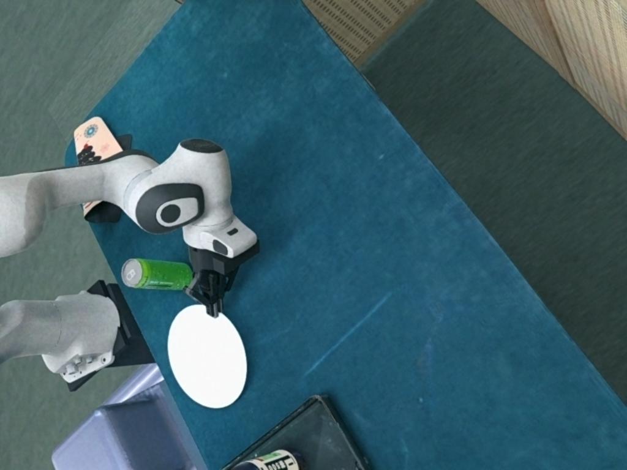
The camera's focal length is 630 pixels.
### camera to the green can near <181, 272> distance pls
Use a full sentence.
Measured from the camera, the green can near <181, 272> is 1.26 meters away.

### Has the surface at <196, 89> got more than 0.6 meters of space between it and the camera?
yes

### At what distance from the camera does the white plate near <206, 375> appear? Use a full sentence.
From where the picture was taken, the white plate near <206, 375> is about 1.24 meters away.

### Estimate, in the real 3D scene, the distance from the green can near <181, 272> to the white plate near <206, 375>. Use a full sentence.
From the green can near <181, 272> to the white plate near <206, 375> it is 0.21 meters.

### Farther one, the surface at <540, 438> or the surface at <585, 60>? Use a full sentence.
Given the surface at <540, 438> and the surface at <585, 60>, the farther one from the lens is the surface at <585, 60>.

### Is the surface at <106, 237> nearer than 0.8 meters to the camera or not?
no

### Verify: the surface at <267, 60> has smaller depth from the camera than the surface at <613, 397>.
no

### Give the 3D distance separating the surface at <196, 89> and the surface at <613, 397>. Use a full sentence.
Measured point to point, the surface at <196, 89> and the surface at <613, 397> are 0.98 meters apart.

